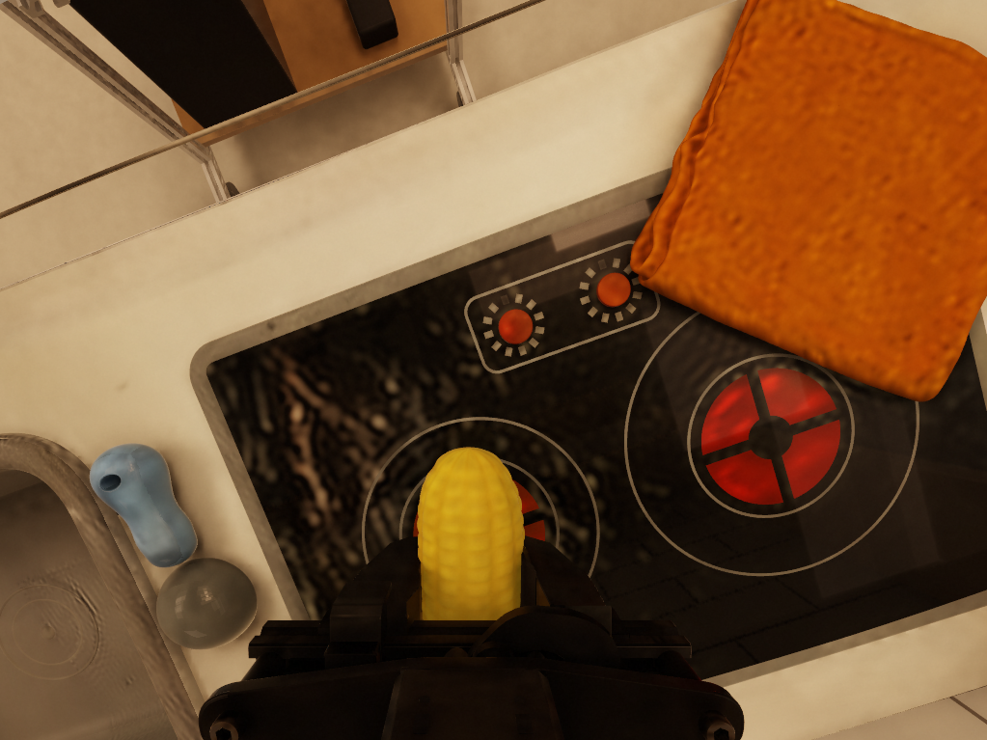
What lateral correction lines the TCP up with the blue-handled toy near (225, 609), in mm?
left: 89 mm

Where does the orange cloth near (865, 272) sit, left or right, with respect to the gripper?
right

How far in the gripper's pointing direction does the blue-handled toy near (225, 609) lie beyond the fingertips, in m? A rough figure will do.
0.01 m

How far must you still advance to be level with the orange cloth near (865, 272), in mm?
7 mm

